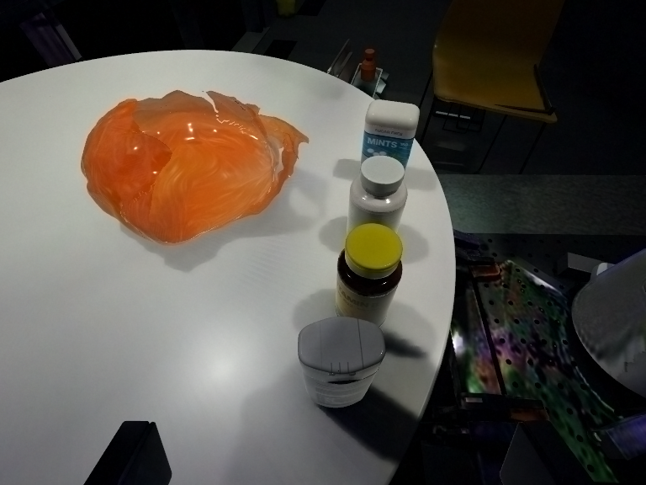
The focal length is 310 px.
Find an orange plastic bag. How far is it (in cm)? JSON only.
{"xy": [142, 187], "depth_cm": 28.9}
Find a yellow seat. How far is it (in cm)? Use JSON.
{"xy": [473, 40], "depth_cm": 121.7}
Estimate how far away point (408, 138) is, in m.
0.347
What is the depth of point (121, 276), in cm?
32.6
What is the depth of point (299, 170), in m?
0.426
